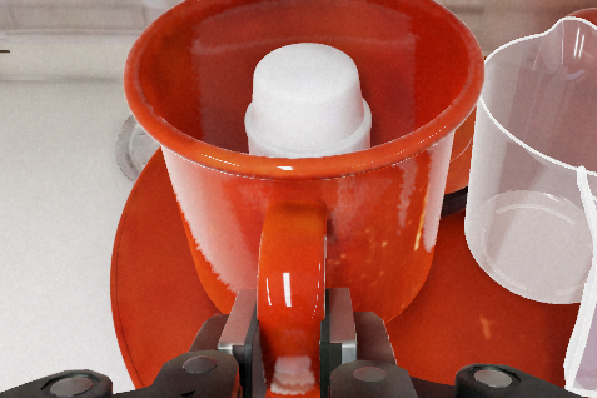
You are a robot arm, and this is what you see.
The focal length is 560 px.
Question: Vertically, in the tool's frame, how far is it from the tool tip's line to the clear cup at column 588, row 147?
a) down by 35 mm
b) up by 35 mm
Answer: b

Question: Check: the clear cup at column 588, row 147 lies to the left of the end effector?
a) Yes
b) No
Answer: b

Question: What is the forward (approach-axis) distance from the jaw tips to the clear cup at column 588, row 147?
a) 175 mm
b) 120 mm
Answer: b

